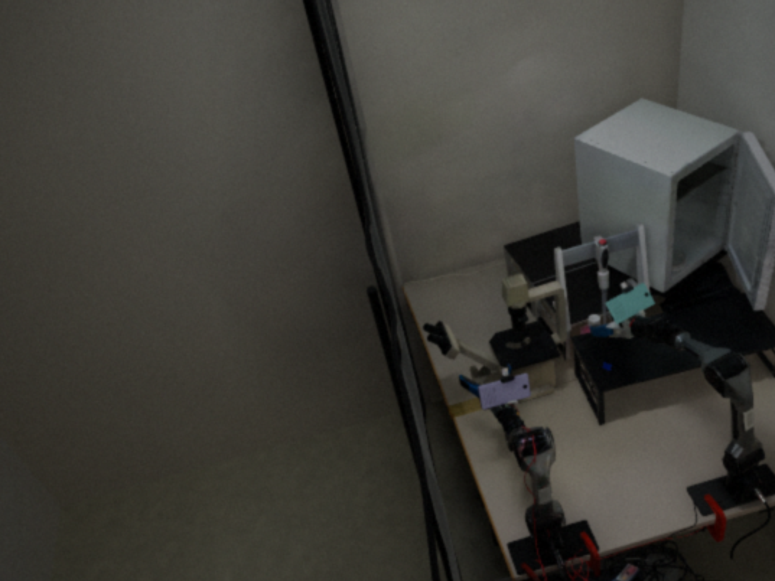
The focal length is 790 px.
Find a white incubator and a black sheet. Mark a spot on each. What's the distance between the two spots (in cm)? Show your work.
White incubator: pixel (661, 154), depth: about 235.9 cm
Black sheet: pixel (706, 286), depth: about 260.9 cm
Difference across the image: about 43.7 cm
Depth difference = 260.9 - 235.9 = 25.0 cm
Total distance = sqrt(difference across the image^2 + depth difference^2) = sqrt(43.7^2 + 25.0^2) = 50.3 cm
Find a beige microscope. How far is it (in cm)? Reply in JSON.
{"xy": [502, 352], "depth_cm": 252.4}
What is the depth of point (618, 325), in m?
2.403
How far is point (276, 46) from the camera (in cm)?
243.5
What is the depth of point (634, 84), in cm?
278.2
